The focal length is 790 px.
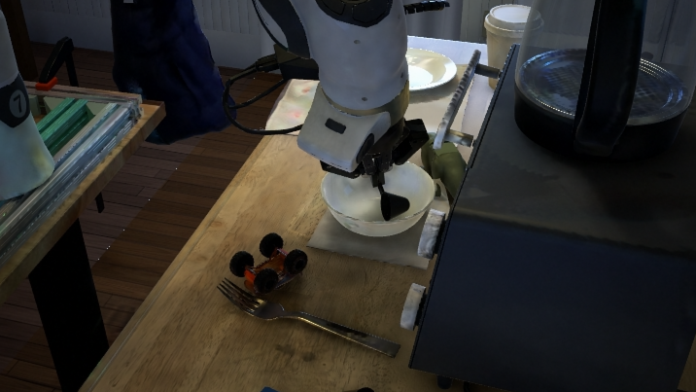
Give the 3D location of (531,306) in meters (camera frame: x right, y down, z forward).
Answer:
(0.151, 0.092, 0.652)

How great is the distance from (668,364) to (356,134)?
0.342 metres

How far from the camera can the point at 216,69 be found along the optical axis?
1.414 meters

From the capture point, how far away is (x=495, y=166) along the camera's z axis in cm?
68.4

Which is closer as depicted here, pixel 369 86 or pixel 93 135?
pixel 369 86

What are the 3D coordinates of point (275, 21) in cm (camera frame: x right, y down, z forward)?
(-6.6, -15.8, 72.0)

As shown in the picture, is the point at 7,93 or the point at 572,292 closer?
the point at 572,292

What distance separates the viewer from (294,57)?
0.840 metres

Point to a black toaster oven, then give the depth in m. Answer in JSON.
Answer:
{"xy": [607, 241], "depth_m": 0.601}

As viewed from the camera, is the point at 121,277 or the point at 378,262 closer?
the point at 378,262

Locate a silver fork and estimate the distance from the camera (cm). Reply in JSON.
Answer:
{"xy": [262, 309], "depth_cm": 83.3}

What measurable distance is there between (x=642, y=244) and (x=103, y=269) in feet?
6.402

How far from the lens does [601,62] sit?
574 mm

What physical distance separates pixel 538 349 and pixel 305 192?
0.431m

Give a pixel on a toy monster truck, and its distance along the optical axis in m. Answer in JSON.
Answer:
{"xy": [243, 263], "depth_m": 0.842}

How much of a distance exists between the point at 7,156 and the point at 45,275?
0.197 meters

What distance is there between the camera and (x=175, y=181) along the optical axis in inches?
105.77

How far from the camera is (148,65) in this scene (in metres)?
1.400

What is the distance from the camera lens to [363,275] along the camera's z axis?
0.882 meters

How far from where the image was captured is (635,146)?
67.4 centimetres
